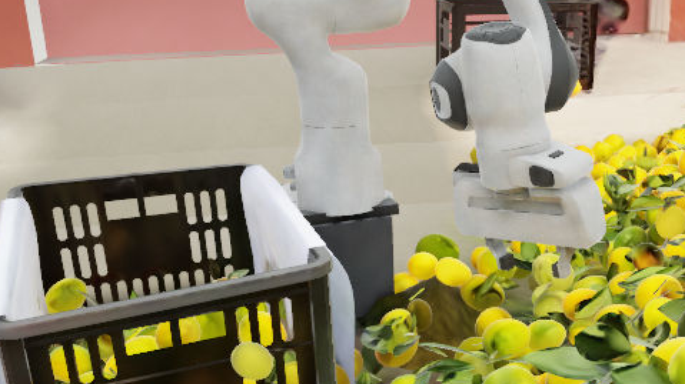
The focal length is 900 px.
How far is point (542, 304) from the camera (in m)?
1.241
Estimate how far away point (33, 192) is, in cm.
129.0
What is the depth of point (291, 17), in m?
1.346
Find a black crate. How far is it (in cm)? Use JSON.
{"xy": [195, 374], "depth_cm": 96.5}
